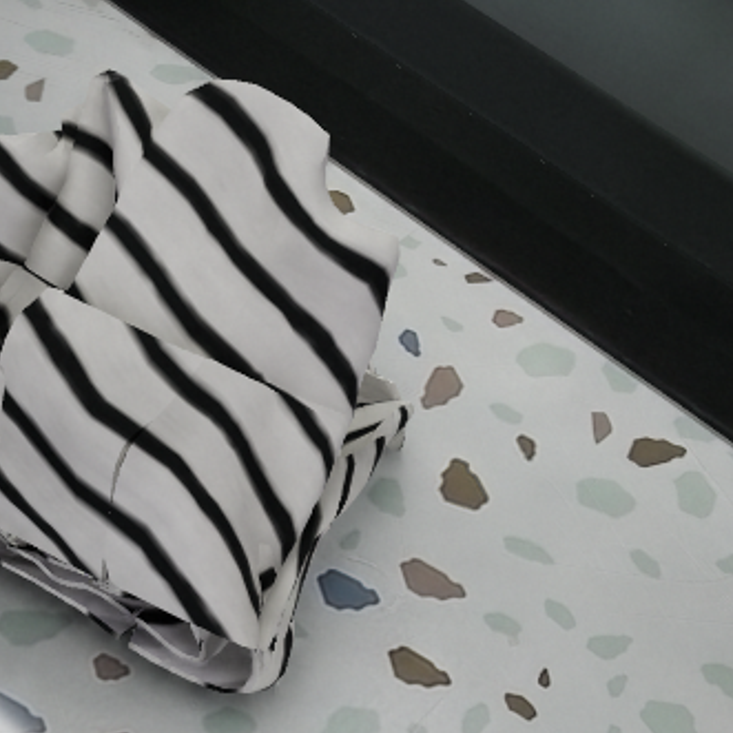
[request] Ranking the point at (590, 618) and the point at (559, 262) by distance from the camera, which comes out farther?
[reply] The point at (559, 262).
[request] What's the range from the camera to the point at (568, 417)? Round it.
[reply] 53 cm.
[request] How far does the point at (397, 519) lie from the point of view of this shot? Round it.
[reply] 49 cm.
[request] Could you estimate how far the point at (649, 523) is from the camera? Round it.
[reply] 50 cm.
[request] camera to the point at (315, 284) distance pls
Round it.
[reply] 40 cm.
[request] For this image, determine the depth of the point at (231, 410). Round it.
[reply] 39 cm.
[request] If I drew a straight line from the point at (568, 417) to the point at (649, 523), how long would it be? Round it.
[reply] 5 cm.
